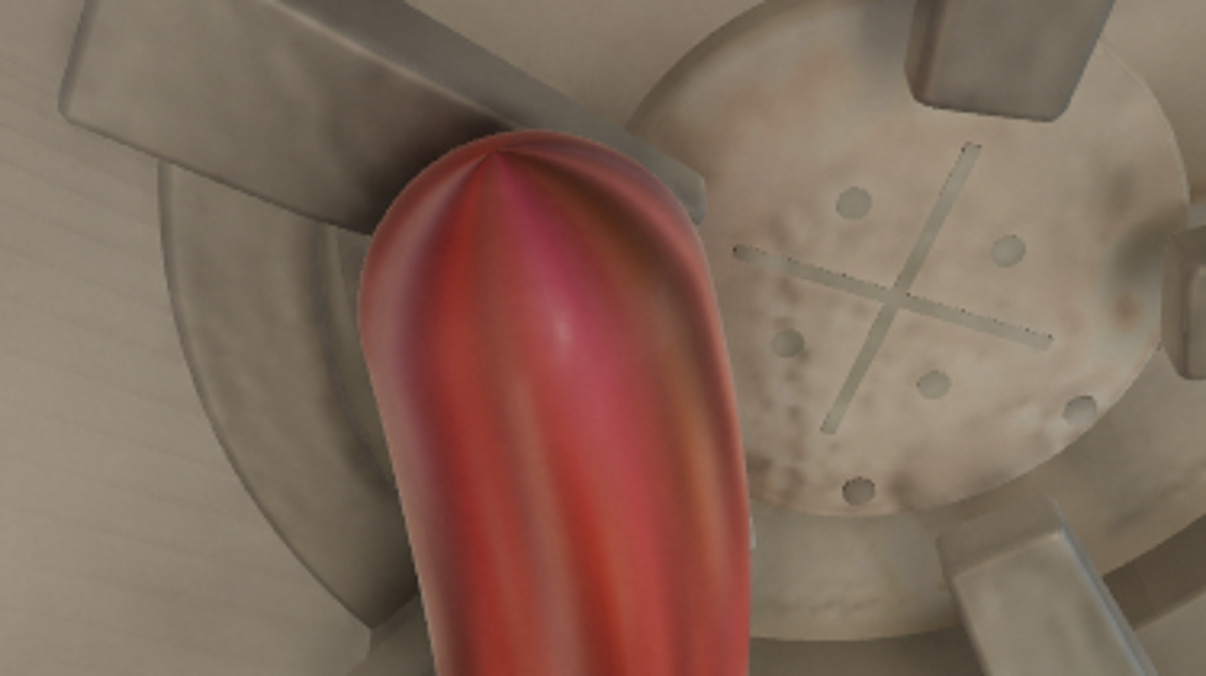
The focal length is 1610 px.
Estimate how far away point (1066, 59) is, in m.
0.118
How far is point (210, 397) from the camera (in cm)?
15.2
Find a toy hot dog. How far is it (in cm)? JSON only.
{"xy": [619, 626], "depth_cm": 11.6}
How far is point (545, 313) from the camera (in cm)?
10.3
